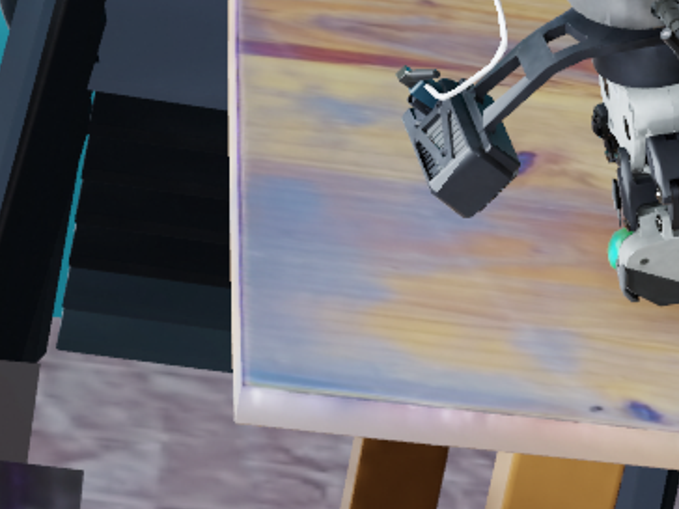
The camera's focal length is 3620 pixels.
Q: distance from camera to the point at (510, 103), in feet?
A: ~5.6 feet
Q: camera to the point at (653, 230) distance pls
Report lengths in feet.
A: ~5.7 feet
Q: depth of the point at (637, 110)
Report lengths in feet.
A: ~5.6 feet
Q: Find the depth of the point at (659, 97). Report lengths in feet.
A: ~5.6 feet
Q: distance camera the point at (633, 269)
Report lengths in feet.
A: ~5.7 feet
Q: distance from camera to the point at (659, 213), in feet?
A: ~5.7 feet
Q: I want to know how far the point at (633, 269) is from the point at (659, 97). Report lengths in feet.
A: ~0.3 feet
